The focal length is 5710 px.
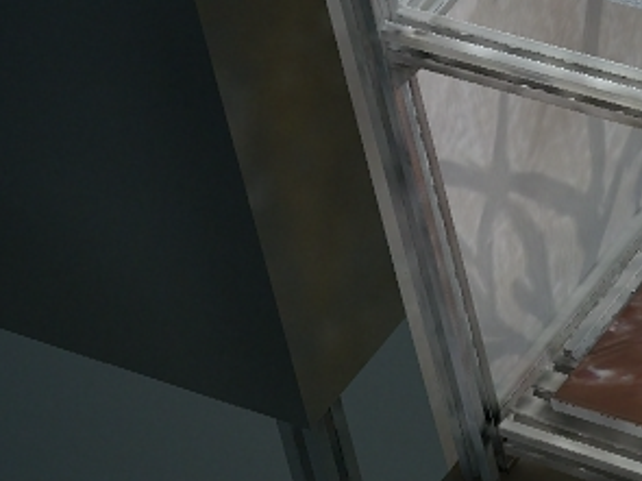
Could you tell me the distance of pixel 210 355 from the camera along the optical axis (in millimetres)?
4518

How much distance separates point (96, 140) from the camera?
440.9 cm

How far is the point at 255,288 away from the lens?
173.99 inches

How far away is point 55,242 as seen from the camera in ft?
14.88

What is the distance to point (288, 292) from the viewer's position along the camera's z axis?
442.7 centimetres

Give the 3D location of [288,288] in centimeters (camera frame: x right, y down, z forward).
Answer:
(-2.5, 3.7, 442.5)

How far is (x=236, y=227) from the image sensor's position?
438.0 centimetres

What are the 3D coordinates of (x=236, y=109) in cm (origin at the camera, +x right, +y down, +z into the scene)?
(-6.4, -9.8, 429.9)

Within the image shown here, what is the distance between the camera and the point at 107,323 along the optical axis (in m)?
4.57

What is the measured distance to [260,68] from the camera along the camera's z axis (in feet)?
14.15

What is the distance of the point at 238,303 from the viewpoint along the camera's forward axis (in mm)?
4447

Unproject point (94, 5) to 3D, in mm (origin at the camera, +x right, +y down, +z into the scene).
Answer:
(-170, -176, 4292)
